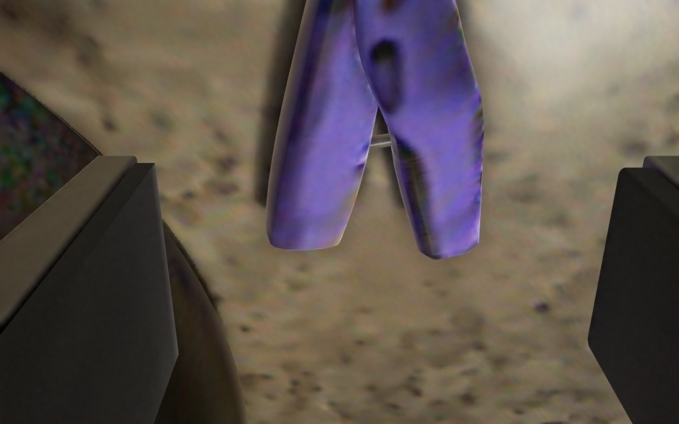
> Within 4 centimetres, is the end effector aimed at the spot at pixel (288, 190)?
Yes
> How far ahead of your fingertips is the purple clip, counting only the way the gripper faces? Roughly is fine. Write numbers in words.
Three centimetres
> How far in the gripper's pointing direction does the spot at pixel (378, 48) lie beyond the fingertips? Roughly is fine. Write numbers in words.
Three centimetres
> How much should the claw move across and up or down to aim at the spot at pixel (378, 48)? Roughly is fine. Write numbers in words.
Left zero centimetres, then up two centimetres
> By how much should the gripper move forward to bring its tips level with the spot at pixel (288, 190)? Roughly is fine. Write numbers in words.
Four centimetres
